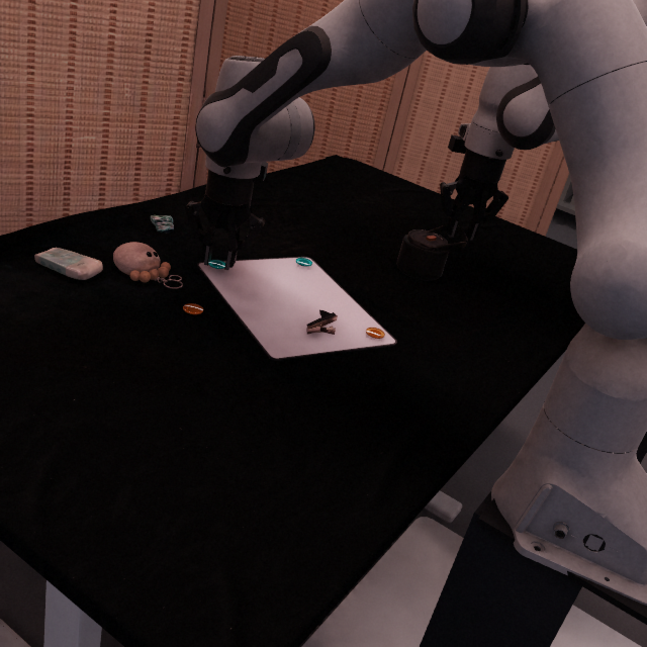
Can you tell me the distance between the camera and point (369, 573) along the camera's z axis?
4.964 ft

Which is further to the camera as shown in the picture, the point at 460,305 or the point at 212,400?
the point at 460,305

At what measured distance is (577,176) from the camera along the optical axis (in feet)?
2.431

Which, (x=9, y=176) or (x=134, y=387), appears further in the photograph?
(x=9, y=176)

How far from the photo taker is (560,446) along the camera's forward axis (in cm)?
81.7

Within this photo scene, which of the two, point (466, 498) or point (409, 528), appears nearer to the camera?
point (409, 528)

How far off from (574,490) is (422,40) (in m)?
0.507

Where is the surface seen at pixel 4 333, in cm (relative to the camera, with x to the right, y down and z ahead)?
(-42.7, 1.3, 100.2)

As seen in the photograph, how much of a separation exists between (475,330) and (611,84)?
641 mm

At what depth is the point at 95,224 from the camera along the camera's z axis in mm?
1346

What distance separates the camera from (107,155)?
5.075 feet

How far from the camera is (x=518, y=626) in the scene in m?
0.903

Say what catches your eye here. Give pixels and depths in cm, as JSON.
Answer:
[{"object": "plush keychain", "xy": [146, 268], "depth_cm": 119.7}, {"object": "white board", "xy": [261, 289], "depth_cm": 125.5}, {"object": "lidded pot", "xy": [416, 261], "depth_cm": 140.9}]

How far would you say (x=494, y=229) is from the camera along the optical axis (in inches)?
69.69

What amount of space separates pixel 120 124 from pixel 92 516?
991 mm

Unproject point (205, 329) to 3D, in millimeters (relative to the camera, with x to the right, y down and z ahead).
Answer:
(-176, 8, 1116)

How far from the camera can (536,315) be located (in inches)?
55.10

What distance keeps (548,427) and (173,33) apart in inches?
43.02
